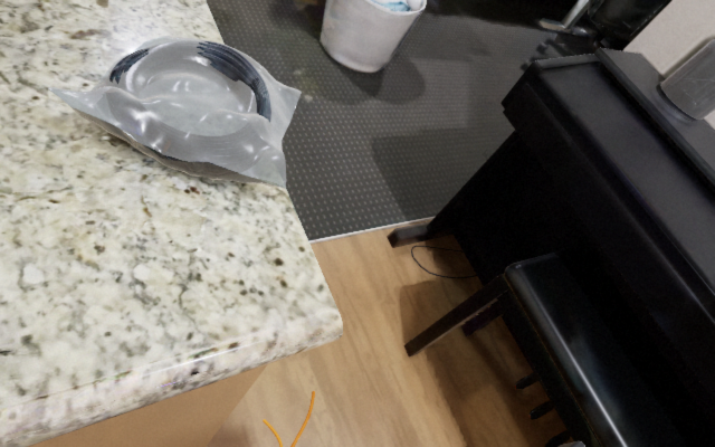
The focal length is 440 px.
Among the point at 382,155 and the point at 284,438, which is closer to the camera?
the point at 284,438

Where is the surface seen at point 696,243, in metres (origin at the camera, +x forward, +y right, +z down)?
(0.809, 0.621, 0.036)

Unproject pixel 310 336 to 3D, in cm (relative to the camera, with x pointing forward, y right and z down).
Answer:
(30.2, -3.2, 7.7)

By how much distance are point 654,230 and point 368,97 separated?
134.2 centimetres

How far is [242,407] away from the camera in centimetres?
105.1

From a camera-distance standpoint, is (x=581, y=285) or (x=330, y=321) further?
(x=581, y=285)

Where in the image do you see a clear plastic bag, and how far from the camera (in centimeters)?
(239, 103), 35.4 centimeters

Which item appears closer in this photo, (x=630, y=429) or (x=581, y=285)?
(x=630, y=429)

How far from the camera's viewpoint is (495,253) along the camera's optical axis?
1563 mm

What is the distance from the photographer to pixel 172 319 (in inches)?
10.55

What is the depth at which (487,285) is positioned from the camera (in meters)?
1.001

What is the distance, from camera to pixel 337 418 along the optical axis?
1123mm

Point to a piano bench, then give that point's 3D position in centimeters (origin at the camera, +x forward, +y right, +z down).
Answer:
[640, 397], at (86.6, 55.5, 34.1)

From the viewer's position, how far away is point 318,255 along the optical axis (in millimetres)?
1374

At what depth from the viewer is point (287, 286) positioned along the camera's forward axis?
1.018ft

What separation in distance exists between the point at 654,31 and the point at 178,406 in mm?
1353

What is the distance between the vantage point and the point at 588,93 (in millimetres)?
977

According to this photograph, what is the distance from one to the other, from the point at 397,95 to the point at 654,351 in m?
1.447

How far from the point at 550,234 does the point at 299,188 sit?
2.707 ft
